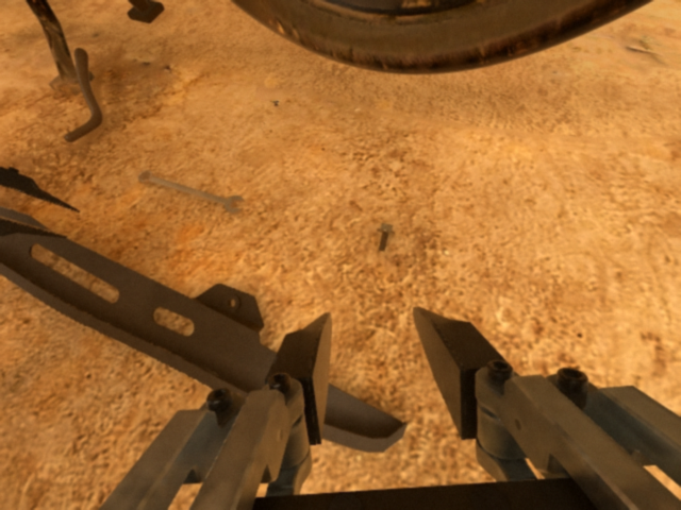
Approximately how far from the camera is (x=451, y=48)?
0.267m

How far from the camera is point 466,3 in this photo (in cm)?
24.3

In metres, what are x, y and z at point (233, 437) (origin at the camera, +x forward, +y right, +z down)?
(0.048, -0.017, 0.029)

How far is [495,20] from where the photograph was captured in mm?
239

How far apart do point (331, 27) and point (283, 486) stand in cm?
35.7

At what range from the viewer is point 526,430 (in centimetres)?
5.3

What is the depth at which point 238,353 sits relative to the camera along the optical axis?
0.851 ft

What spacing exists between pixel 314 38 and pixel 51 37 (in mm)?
387

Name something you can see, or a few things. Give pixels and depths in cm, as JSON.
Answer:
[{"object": "chain guard", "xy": [230, 356], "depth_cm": 26.1}, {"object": "silver wrench", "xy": [238, 199], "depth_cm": 34.3}]

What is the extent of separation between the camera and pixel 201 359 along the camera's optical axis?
26.6 centimetres

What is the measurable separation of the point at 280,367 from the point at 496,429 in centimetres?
5.4

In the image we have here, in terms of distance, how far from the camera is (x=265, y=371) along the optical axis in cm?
25.3

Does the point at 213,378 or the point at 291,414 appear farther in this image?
the point at 213,378

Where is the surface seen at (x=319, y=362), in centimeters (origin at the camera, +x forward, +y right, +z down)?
(9.0, -0.6, 3.3)

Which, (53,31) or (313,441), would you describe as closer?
(313,441)

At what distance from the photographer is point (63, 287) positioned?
308 mm
